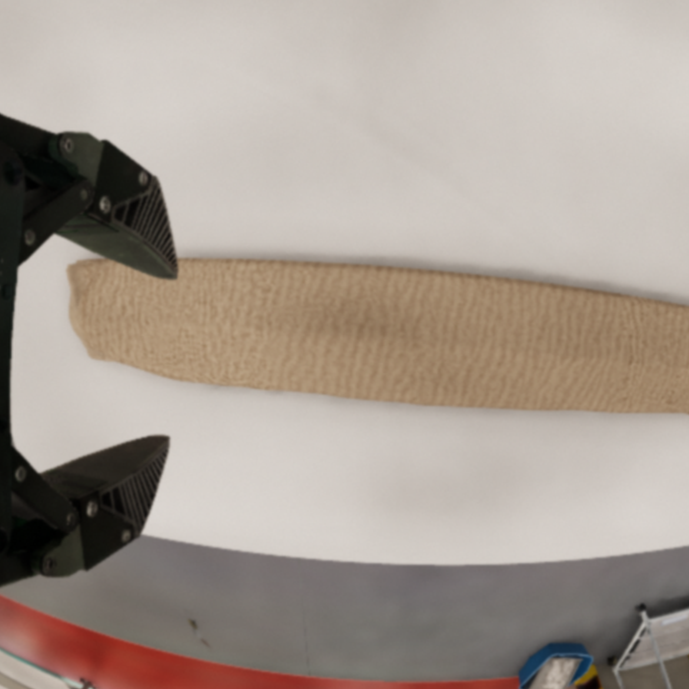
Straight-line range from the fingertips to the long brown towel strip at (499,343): 19.1 centimeters.
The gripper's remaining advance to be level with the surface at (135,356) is 9.7 centimeters.
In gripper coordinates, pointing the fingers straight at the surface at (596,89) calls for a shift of 25.1 centimeters to the right and 18.6 centimeters up.
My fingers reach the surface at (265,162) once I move 2.3 centimeters to the right, 13.0 centimeters up and 7.6 centimeters forward.
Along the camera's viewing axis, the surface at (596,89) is 22.7 centimeters out.
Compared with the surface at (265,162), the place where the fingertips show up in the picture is lower.
